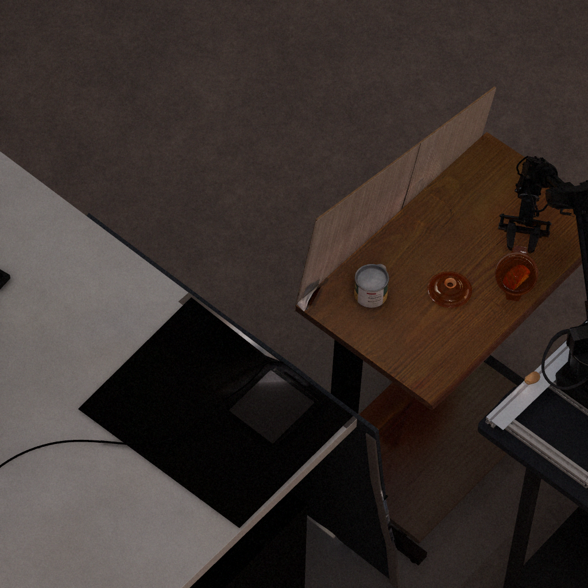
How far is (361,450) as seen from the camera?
413.0cm

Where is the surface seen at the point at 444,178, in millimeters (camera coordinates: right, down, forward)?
(308, -236, 4368)

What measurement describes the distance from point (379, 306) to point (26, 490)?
783 mm

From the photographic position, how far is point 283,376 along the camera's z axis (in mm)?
4046

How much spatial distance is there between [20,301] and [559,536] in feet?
4.100

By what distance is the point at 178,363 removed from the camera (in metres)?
4.079

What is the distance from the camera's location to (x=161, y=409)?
4.018 meters

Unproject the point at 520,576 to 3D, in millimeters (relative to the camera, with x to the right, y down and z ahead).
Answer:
(467, 582, 4414)

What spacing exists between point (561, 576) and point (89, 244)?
3.945 feet

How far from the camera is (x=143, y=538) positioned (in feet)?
12.663

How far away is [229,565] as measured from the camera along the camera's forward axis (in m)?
4.126

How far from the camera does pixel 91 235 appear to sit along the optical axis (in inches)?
167.62

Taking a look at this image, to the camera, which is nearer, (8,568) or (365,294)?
(8,568)

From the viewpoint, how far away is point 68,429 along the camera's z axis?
3.993 metres

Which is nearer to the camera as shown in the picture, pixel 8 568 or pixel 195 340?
pixel 8 568

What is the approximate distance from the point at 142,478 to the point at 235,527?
0.202m
